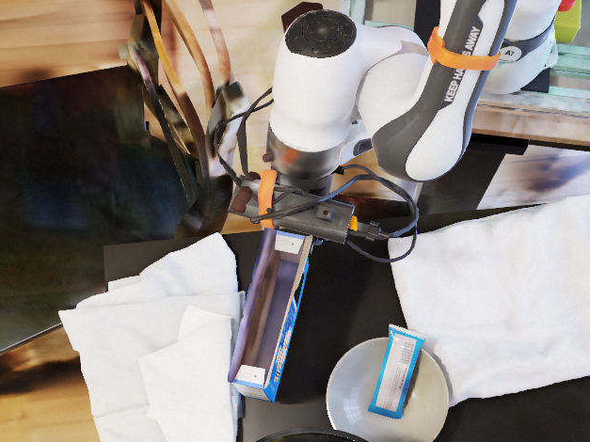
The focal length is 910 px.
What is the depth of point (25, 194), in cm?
164.9
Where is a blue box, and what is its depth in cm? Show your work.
Pixel: (255, 341)
Edge pixels: (248, 397), (289, 233)
Size in the image = √((289 − 248)² + (397 − 233)²) = 169 px
Physical size ≈ 21.2 cm
Depth = focal length × physical size ÷ size in the image = 910 × 21.2 ÷ 169 = 114.2 cm
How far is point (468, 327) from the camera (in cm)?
131.3
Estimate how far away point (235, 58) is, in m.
2.245
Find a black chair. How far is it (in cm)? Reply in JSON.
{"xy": [80, 158], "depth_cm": 167.4}
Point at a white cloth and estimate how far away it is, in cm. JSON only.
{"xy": [112, 343], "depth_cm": 126.4}
